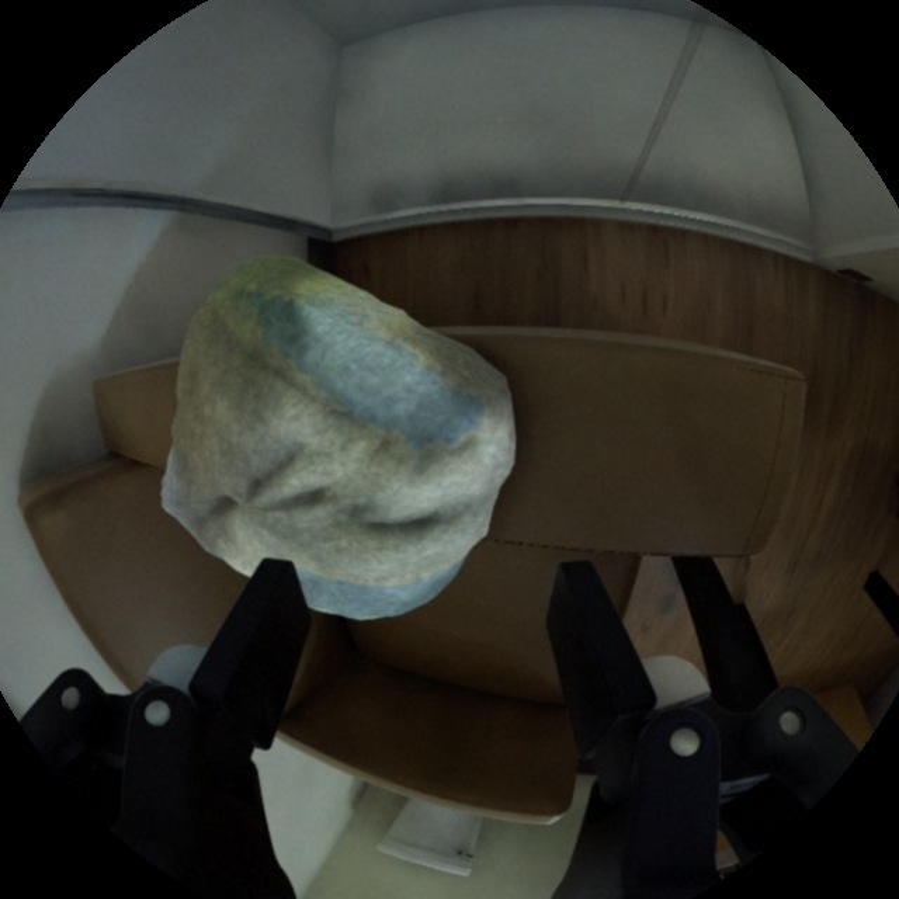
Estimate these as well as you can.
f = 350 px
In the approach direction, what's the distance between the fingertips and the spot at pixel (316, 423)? 4.1 cm
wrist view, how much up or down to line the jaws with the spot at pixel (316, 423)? up by 2.7 cm
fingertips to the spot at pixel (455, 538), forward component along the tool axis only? 4.3 cm
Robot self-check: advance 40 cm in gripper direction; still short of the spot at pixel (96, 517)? no
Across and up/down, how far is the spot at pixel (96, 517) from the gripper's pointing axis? left by 39.3 cm; down by 10.2 cm
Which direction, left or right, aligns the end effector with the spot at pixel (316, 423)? left
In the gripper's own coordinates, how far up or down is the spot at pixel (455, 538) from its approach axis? down by 1.7 cm
